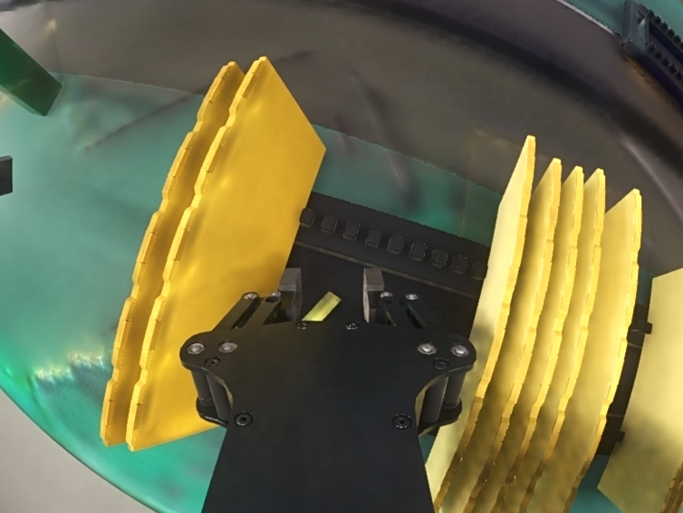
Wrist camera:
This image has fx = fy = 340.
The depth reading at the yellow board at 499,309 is 14.1 centimetres.
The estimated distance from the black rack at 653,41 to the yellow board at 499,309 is 60.5 centimetres.
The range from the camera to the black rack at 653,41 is 30.8 centimetres.
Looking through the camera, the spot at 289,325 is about 10.9 centimetres away.
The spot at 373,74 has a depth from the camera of 29.8 centimetres.
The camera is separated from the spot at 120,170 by 28.3 centimetres.
